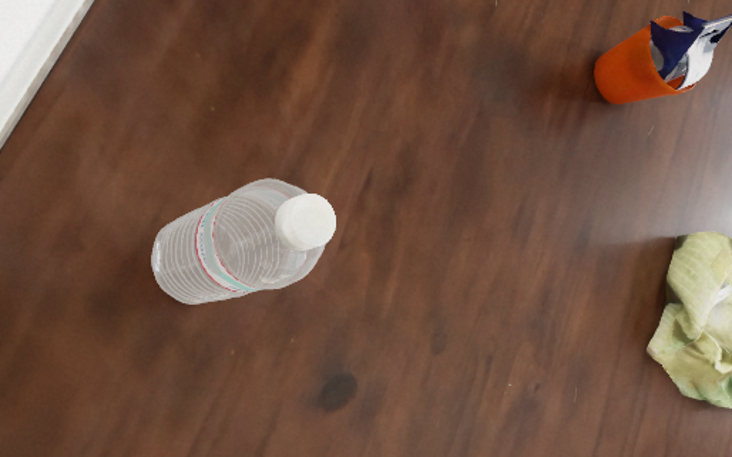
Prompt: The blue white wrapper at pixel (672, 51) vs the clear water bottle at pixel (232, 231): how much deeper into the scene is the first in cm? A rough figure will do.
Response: 31

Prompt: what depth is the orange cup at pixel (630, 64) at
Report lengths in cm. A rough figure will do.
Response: 81

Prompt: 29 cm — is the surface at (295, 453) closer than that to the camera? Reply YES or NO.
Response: NO

